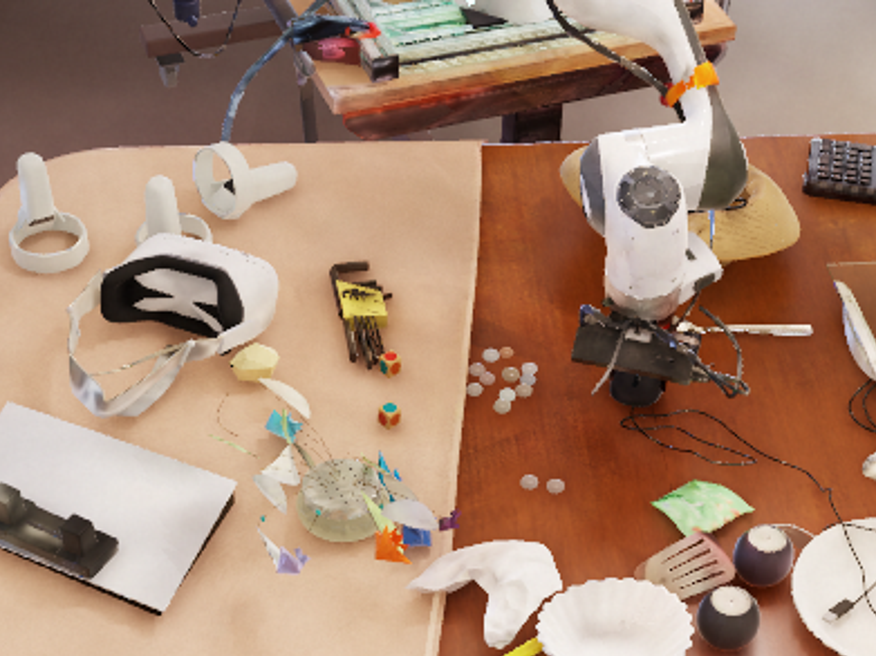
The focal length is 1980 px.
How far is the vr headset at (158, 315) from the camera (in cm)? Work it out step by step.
Physical size ≈ 25.4 cm
Endpoints: (69, 375), (249, 255)
Size in the image = √((249 − 69)² + (375 − 255)²) = 216 px
Depth = focal length × physical size / size in the image = 1980 × 25.4 / 216 = 232.8 cm
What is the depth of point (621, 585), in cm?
207.9
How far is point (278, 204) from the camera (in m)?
2.560
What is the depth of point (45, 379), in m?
2.282
